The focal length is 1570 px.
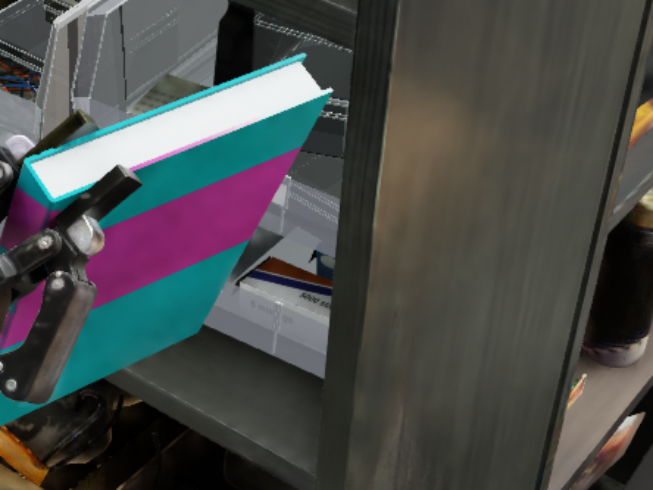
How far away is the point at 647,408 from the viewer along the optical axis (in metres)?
2.397

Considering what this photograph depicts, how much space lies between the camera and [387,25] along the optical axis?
0.888 meters

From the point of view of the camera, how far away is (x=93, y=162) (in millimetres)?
681

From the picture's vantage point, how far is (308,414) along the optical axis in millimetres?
1189

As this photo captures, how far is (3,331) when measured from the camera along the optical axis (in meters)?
0.749

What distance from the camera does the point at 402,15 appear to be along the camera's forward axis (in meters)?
0.885

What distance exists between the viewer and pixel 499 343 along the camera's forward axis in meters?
1.279

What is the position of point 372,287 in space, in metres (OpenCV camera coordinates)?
(0.029, 0.027, 1.010)

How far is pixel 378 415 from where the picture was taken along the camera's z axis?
111.5 centimetres

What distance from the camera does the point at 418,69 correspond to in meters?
0.933
